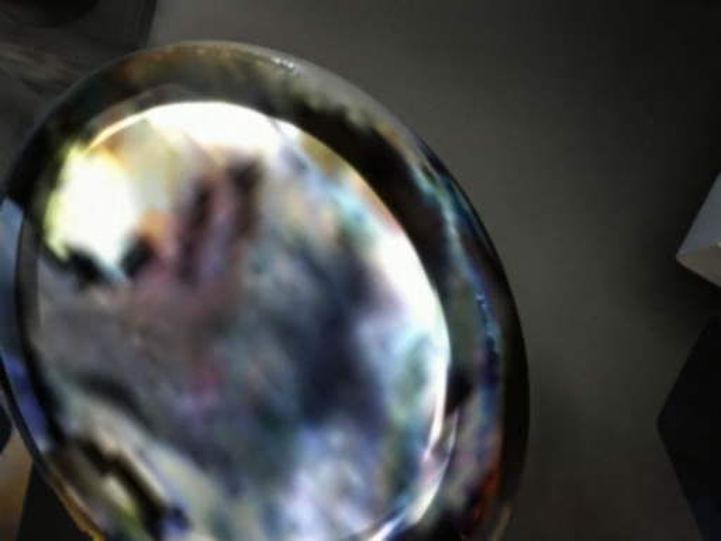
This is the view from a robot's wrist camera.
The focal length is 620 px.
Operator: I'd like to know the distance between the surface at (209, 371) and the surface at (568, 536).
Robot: approx. 0.090 m
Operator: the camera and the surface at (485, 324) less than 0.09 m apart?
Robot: yes
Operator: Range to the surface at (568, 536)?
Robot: approx. 0.120 m
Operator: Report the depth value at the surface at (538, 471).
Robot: approx. 0.121 m
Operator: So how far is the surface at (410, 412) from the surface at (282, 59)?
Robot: approx. 0.041 m
